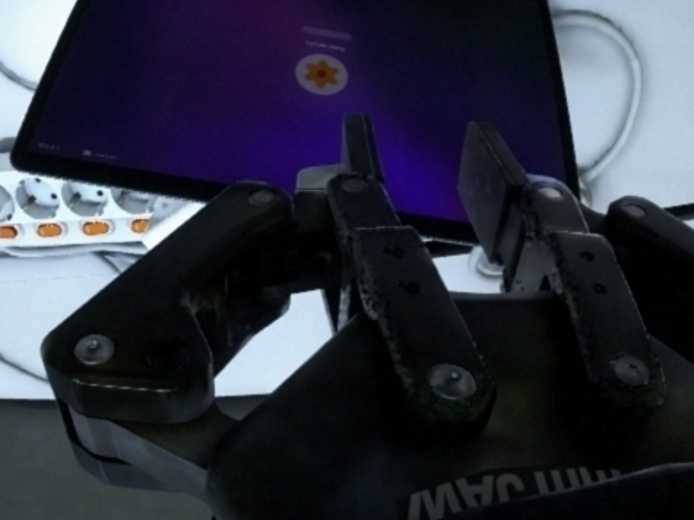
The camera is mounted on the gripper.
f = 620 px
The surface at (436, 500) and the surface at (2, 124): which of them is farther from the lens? The surface at (2, 124).
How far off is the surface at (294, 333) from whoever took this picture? 58.8 cm.
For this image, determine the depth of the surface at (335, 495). 6.7 cm.
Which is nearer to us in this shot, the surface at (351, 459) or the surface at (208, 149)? The surface at (351, 459).
